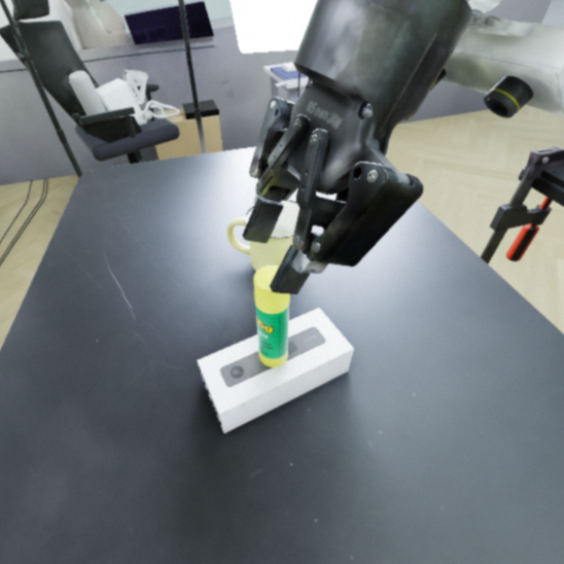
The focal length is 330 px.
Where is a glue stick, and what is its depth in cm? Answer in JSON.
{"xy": [271, 339], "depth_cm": 30.3}
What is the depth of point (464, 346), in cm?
39.0
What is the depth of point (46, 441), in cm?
34.2
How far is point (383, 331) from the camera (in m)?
0.413
